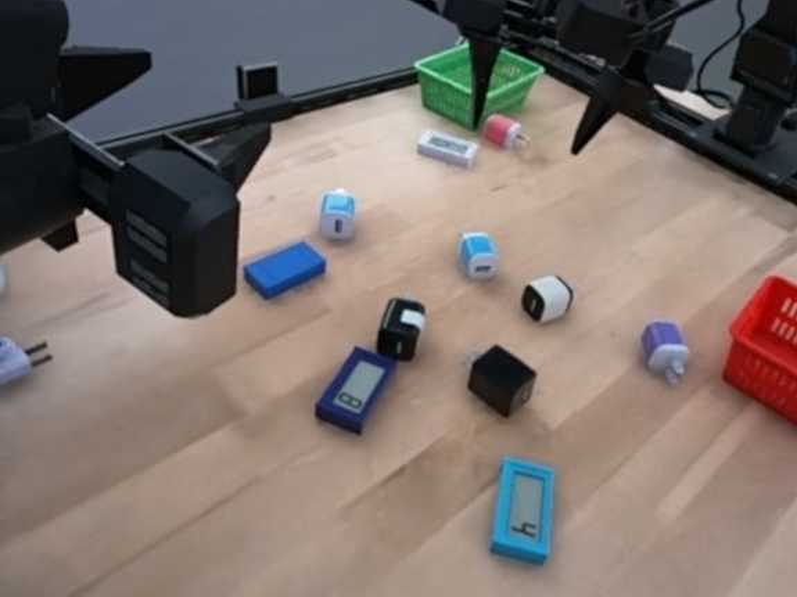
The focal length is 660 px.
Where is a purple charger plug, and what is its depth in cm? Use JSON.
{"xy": [670, 358], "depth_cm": 51.9}
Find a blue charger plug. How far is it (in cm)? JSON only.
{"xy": [473, 261], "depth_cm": 57.3}
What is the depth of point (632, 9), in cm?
38.9
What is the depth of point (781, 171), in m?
0.787
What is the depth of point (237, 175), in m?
0.304
